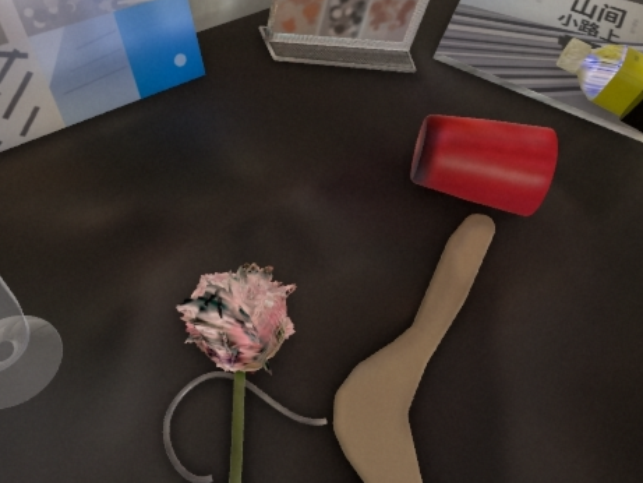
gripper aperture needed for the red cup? 6.7 cm.
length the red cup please 10.4 cm.
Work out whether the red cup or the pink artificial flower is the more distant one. The red cup.
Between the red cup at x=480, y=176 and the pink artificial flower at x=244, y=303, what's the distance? 20.9 cm.
